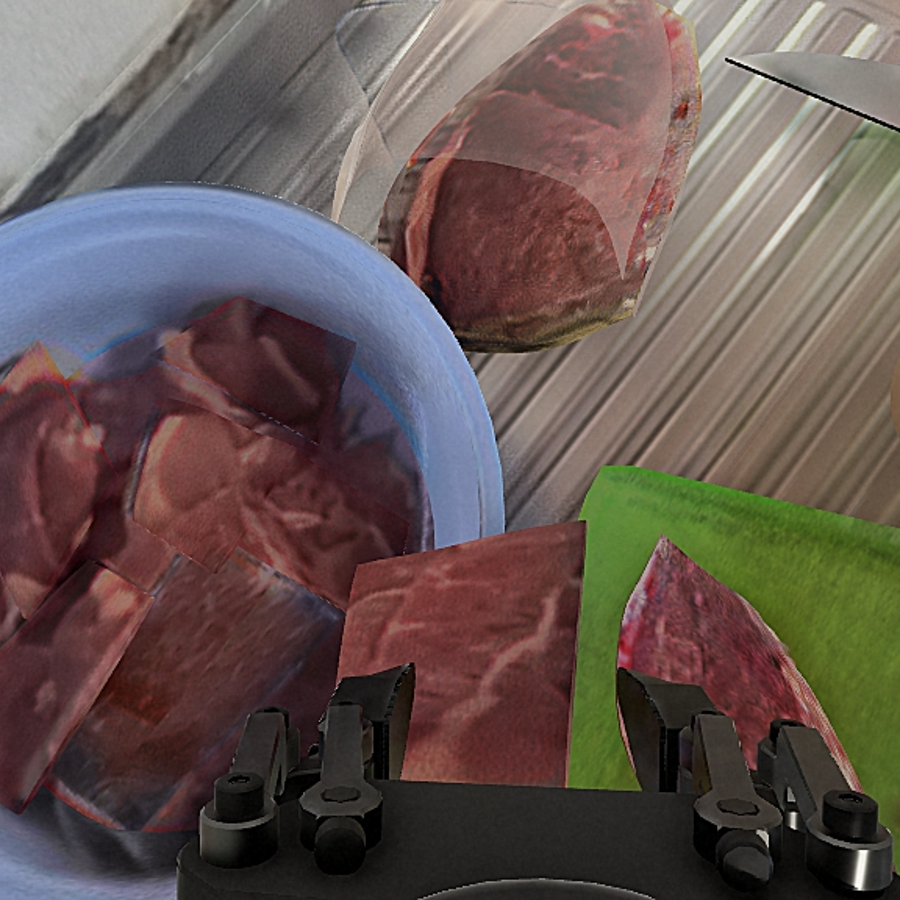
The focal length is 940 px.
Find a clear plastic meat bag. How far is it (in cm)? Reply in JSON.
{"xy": [508, 100], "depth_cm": 35.7}
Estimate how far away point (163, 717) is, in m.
0.343
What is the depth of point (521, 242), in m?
0.373
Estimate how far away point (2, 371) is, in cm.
37.4
